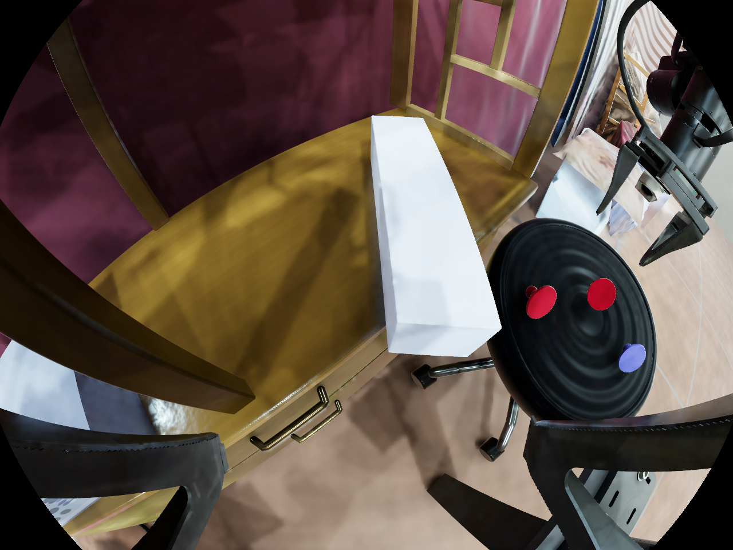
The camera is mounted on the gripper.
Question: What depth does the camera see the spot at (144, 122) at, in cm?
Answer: 19.1 cm

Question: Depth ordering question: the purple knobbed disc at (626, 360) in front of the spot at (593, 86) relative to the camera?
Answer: yes

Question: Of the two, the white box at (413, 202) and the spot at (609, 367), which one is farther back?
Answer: the spot at (609, 367)

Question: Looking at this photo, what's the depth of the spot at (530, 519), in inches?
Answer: 5.6 in

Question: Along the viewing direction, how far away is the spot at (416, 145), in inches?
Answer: 8.6 in

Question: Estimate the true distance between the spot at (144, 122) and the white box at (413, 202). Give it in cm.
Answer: 29.5 cm

